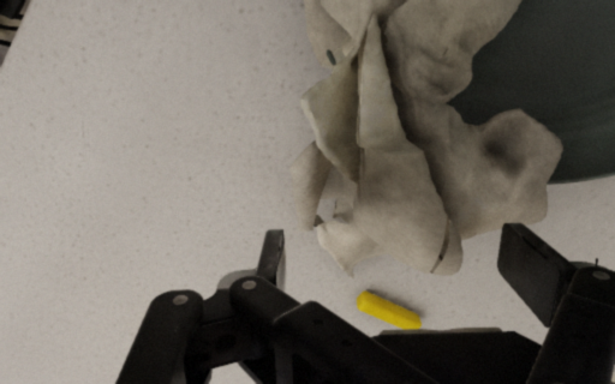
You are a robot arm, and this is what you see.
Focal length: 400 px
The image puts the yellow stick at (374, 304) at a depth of 28.4 cm.
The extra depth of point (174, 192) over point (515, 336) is 15.6 cm.
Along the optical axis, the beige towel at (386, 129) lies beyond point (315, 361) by 6.7 cm.
